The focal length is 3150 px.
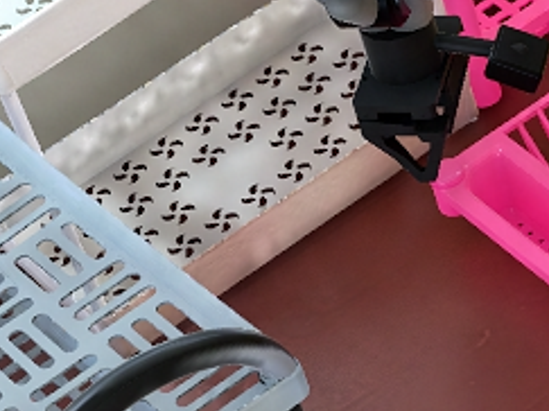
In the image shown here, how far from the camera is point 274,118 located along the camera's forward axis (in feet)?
8.693

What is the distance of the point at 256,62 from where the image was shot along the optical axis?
2703 mm

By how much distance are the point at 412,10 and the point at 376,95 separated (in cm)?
9.1

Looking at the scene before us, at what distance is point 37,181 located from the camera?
223.0cm

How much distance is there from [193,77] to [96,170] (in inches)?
4.49

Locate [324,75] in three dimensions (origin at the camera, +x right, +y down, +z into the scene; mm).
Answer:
(42, -110, 2673)

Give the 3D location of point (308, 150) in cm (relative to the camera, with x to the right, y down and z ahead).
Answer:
(2.8, -4.6, 261.0)

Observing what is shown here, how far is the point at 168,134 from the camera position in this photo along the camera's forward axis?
2670mm

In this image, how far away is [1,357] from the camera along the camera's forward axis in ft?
8.025

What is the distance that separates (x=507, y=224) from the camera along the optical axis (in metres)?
2.409

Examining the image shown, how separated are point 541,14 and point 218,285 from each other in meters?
0.351

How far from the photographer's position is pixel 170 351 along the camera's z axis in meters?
1.946

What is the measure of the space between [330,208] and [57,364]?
1.666 feet

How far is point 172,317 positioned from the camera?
2501 millimetres

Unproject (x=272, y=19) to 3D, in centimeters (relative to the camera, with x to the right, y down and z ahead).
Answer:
(-0.2, -15.9, 269.5)

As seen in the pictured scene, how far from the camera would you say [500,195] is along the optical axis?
2.491 meters
